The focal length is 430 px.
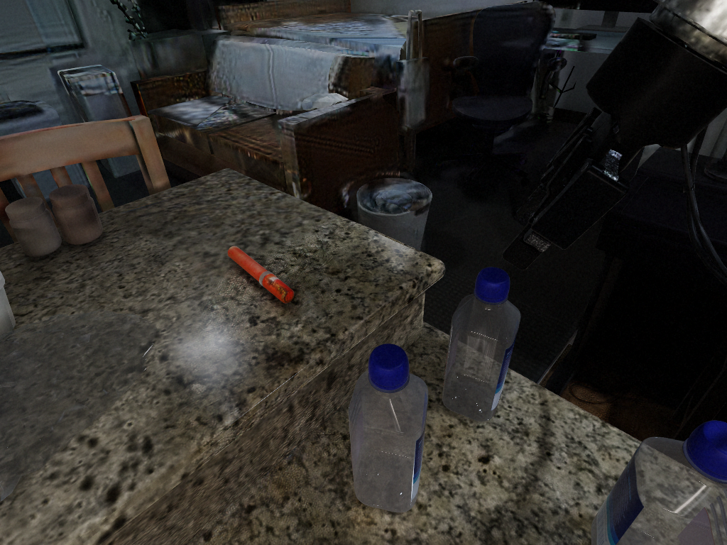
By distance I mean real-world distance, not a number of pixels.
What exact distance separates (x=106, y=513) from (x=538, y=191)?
413 mm

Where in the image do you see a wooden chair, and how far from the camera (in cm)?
[139,132], 77.0 cm

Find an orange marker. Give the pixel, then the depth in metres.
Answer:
(260, 274), 0.489 metres

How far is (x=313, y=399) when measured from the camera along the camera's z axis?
44.9 cm

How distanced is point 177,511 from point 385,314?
10.24 inches

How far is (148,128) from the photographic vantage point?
77.9cm

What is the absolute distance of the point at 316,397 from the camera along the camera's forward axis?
0.452 m

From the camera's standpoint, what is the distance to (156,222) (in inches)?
24.89

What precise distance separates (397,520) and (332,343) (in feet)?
0.569

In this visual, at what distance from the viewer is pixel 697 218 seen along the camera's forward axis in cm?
39.9

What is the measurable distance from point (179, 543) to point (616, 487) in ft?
1.220

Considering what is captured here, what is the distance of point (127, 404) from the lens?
14.55 inches

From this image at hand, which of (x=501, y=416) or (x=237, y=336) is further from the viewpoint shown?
(x=501, y=416)

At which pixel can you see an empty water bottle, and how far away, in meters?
[484,331], 0.403 meters

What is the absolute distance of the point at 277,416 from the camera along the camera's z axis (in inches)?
16.25

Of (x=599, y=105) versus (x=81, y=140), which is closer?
(x=599, y=105)

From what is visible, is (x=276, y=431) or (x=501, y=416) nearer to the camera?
(x=276, y=431)

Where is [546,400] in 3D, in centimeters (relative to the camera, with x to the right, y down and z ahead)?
(21.3, 14.9, 49.8)

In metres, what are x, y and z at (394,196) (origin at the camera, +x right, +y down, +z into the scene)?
(0.154, -0.380, 2.128)

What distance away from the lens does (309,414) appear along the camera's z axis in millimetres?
454
